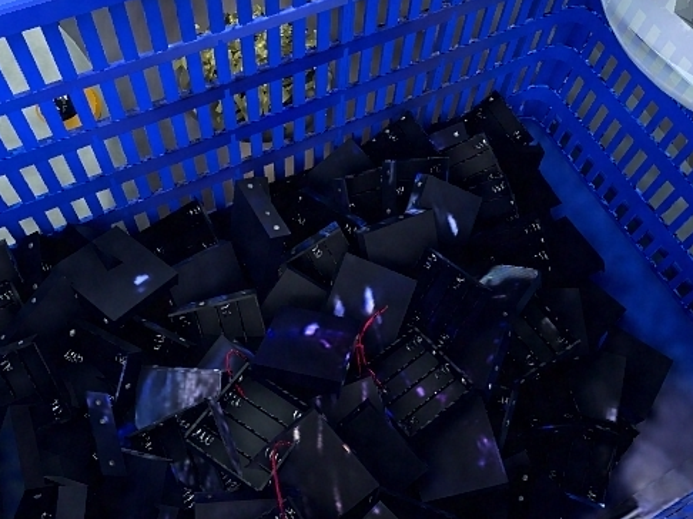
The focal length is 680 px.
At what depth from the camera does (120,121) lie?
1.446 ft

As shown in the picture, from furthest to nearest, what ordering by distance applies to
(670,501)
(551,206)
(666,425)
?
(551,206), (666,425), (670,501)

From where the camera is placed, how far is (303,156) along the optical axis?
572 millimetres

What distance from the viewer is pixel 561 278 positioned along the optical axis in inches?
22.77

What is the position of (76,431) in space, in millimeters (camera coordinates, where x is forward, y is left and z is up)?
(433, 175, -111)

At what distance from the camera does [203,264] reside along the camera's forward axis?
494 mm

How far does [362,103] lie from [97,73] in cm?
22.1

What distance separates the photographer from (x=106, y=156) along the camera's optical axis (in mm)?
460

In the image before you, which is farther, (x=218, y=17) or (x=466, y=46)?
(x=466, y=46)

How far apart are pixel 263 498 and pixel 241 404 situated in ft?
0.212

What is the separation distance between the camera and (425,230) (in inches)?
20.46

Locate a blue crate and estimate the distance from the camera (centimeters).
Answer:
[669,468], 55.1 centimeters

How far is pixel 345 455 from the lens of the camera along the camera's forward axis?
1.348 feet

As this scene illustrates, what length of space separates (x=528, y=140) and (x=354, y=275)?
238 mm

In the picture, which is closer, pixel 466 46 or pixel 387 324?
pixel 387 324

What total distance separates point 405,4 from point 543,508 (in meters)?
0.973

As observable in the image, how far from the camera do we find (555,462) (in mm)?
530

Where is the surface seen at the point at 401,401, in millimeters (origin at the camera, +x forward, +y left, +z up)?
(467, -38, -98)
